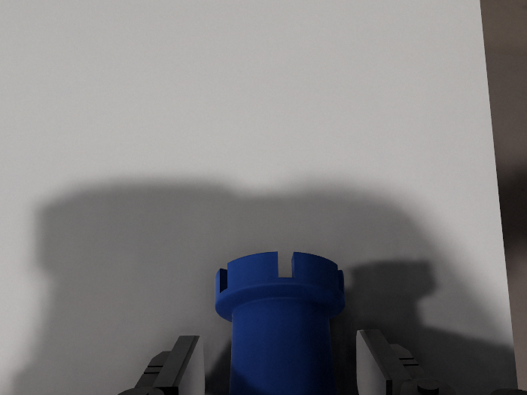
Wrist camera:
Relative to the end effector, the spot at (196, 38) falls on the left.
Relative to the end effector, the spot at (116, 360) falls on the left.
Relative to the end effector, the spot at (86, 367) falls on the left.
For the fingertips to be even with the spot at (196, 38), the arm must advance 92 mm.
